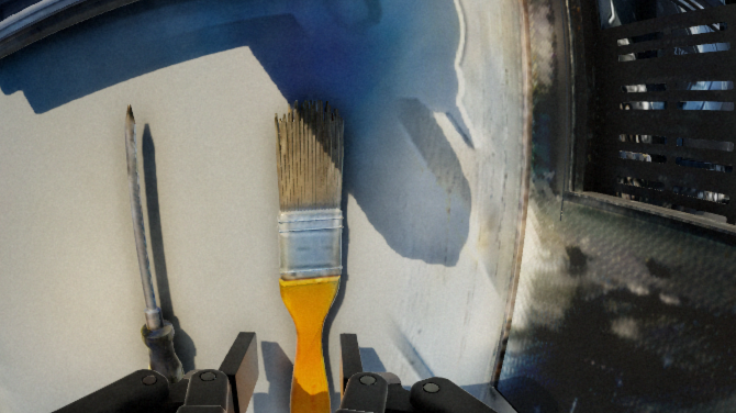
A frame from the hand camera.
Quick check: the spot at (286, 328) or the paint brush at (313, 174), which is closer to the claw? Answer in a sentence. Considering the spot at (286, 328) and the paint brush, the one nearest the gripper tips turns out to be the spot at (286, 328).
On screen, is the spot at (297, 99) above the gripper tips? Yes.
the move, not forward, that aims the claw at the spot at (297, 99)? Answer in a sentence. To line the gripper up with the spot at (297, 99), it should move 0.1 cm to the left and 10.5 cm up.
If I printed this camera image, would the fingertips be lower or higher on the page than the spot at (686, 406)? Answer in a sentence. In the camera image, the fingertips appear higher than the spot at (686, 406).
